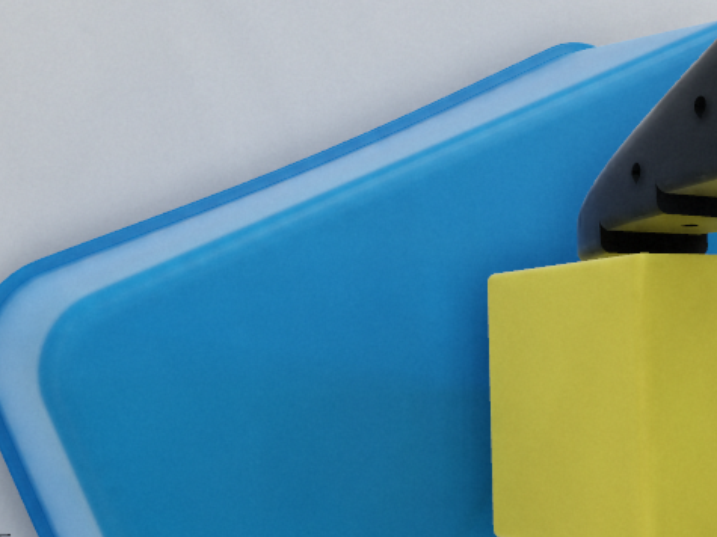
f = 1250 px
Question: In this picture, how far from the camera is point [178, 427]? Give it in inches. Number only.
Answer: 4.6

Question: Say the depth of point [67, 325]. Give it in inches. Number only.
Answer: 4.4

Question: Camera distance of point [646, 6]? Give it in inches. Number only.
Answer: 7.1

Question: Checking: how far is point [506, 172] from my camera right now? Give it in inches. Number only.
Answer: 5.1

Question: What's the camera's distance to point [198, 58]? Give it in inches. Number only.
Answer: 6.1

